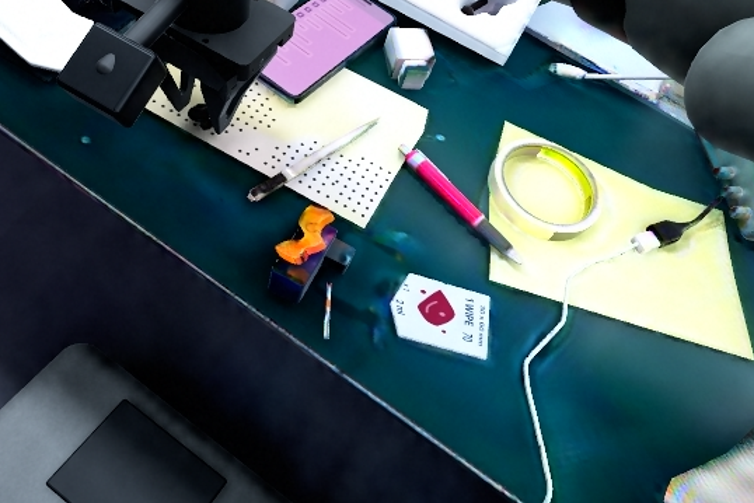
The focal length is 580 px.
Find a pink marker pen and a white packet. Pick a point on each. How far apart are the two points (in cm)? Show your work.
Pink marker pen: at (460, 201), depth: about 45.6 cm
White packet: at (428, 307), depth: about 41.6 cm
Offset in the image plane: about 8.6 cm
Depth offset = 45.6 - 41.6 = 4.0 cm
Distance = sqrt(offset in the image plane^2 + depth offset^2) = sqrt(8.6^2 + 4.0^2) = 9.5 cm
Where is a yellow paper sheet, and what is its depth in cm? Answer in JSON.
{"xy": [634, 285], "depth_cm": 46.2}
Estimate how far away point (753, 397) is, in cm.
43.4
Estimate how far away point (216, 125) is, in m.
0.429
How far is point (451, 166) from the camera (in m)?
0.491
